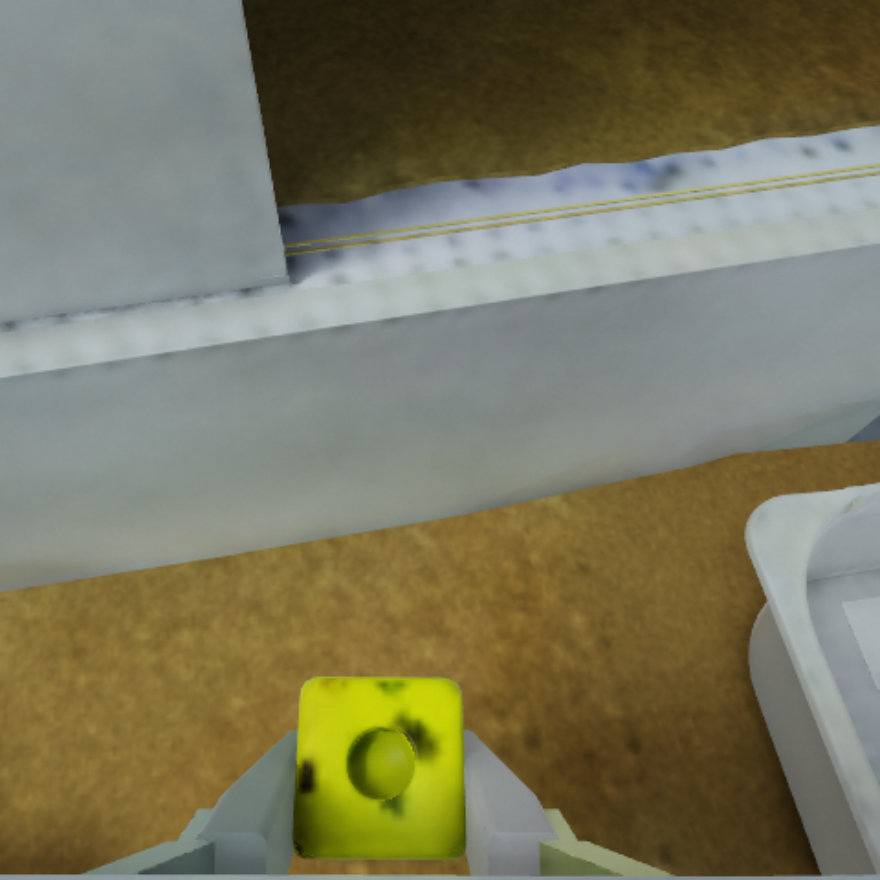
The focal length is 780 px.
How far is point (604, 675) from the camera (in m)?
0.452
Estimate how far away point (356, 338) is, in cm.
28.8
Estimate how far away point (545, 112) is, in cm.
32.8
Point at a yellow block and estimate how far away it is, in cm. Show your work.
Pixel: (384, 772)
Opposite edges: (295, 768), (463, 768)
Apparent size = 463 - 295 = 168 px
True size ~ 3.5 cm
Depth = focal length * true size / apparent size = 780 * 3.5 / 168 = 16.2 cm
